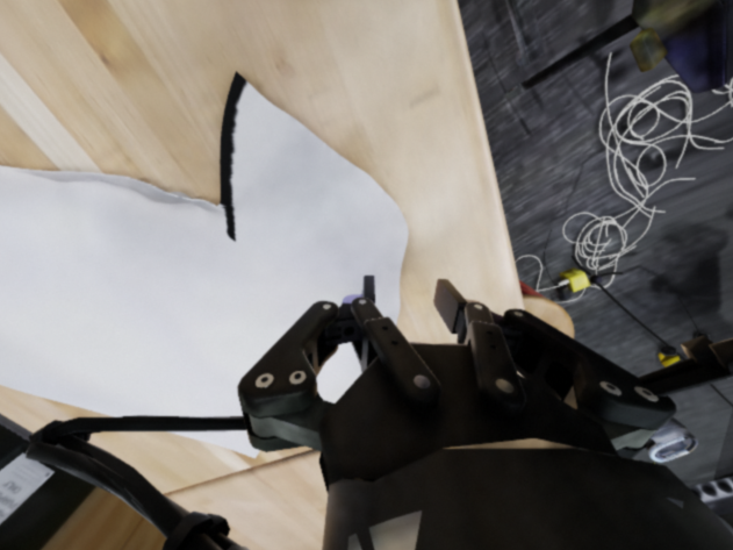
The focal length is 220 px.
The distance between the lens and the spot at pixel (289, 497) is 33.6cm.
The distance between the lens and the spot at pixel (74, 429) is 7.4cm.
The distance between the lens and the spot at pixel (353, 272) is 18.5cm.
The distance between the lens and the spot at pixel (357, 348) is 11.7cm.
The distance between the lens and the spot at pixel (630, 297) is 133.4cm.
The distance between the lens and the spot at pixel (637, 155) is 104.6cm.
